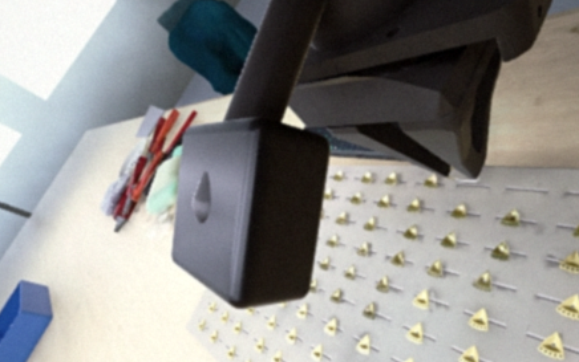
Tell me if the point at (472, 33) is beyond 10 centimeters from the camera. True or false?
false
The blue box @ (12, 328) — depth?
64.2 centimeters
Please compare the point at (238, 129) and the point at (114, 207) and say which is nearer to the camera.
the point at (238, 129)
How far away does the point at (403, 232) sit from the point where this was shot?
19.8 centimeters
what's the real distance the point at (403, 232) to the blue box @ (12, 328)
79.4 centimeters
